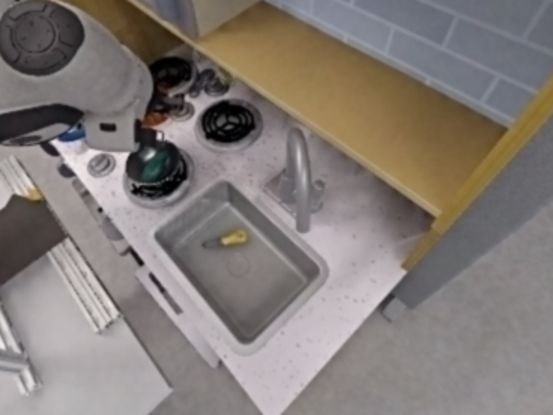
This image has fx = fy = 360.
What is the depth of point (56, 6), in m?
0.31
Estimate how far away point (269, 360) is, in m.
0.48
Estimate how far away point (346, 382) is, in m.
0.98
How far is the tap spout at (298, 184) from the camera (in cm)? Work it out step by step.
Physical size: about 13.0 cm
Opposite edges: (294, 126), (302, 233)
Size in pixels = sqrt((302 - 294)^2 + (233 - 126)^2) = 107 px
Distance = focal length * physical size / size in pixels = 360 * 13.0 / 107 = 43.7 cm
